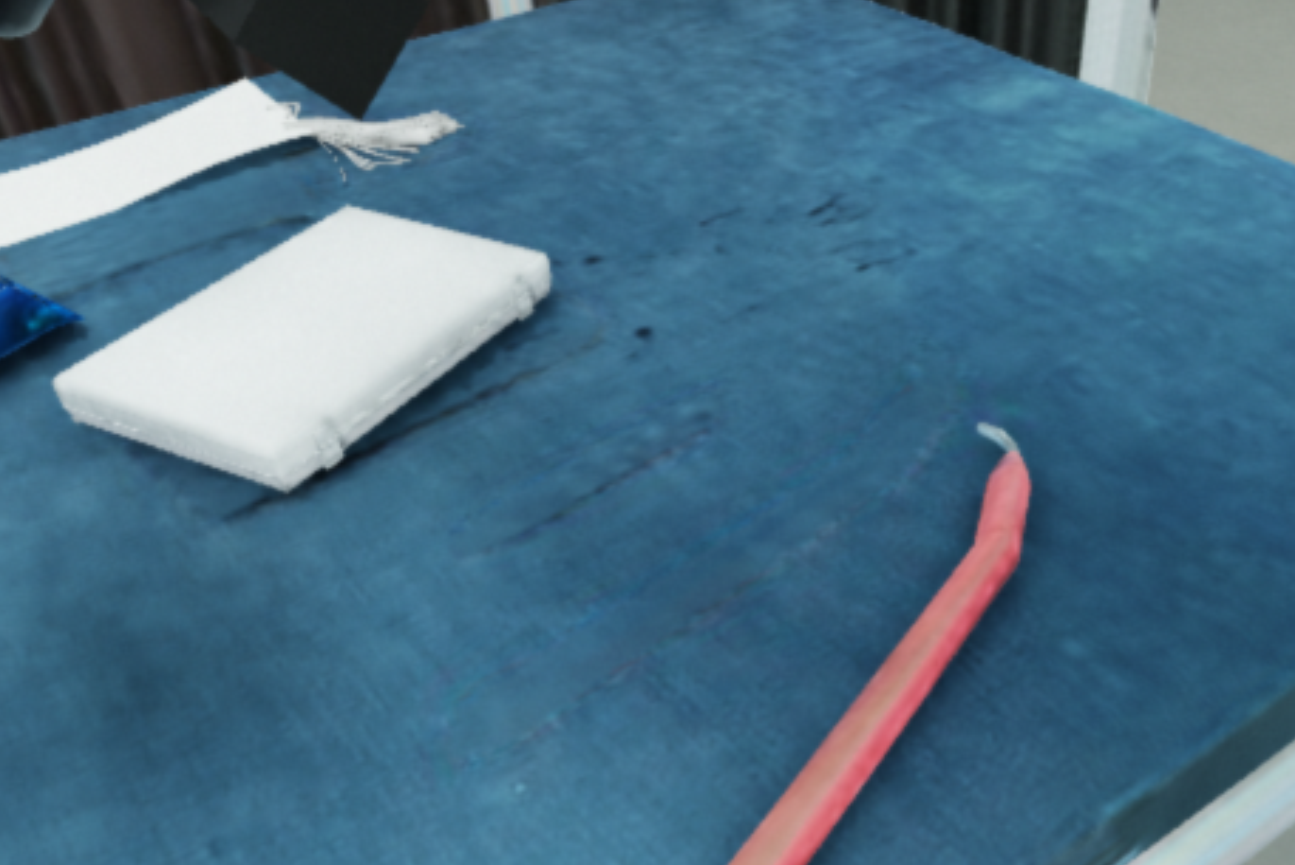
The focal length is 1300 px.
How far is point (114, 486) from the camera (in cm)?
40.4
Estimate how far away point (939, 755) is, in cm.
31.8
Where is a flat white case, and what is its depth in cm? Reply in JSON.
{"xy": [253, 353], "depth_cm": 42.5}
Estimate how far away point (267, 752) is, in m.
0.322
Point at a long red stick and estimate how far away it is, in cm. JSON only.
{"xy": [1001, 514], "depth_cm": 36.6}
